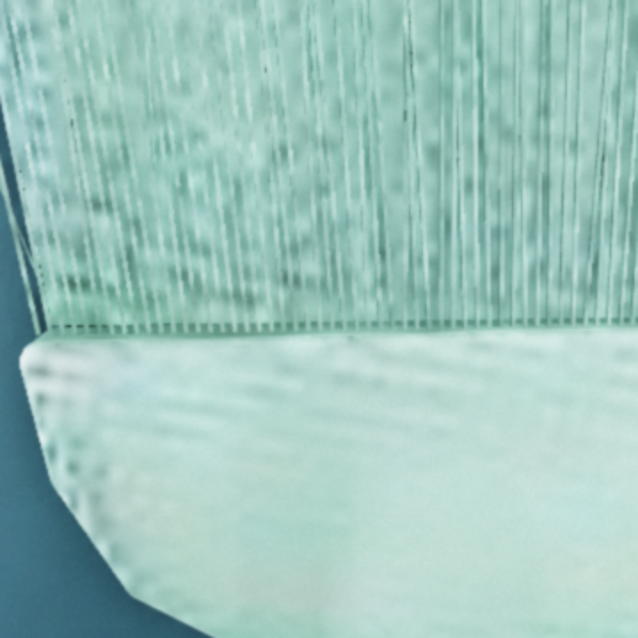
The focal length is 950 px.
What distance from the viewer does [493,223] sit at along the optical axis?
0.123m

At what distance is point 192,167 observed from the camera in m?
0.124

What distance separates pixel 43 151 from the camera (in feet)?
0.411

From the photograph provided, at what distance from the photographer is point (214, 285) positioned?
0.420 ft

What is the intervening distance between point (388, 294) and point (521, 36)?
3.7 cm

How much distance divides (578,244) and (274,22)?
4.8 centimetres

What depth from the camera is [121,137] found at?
0.124 m

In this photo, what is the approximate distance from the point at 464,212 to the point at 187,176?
0.036 m

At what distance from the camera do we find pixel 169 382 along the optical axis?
128 millimetres

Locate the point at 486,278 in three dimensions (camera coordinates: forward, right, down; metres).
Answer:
(0.124, 0.022, -0.005)

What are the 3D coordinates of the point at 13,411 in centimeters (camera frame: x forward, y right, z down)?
(14.1, -4.3, 1.3)

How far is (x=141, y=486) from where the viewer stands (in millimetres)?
133

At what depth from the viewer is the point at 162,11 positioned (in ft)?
0.392

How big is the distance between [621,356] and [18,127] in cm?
8.3

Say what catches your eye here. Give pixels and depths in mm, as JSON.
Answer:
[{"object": "light green hand brush", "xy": [459, 87], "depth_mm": 118}]
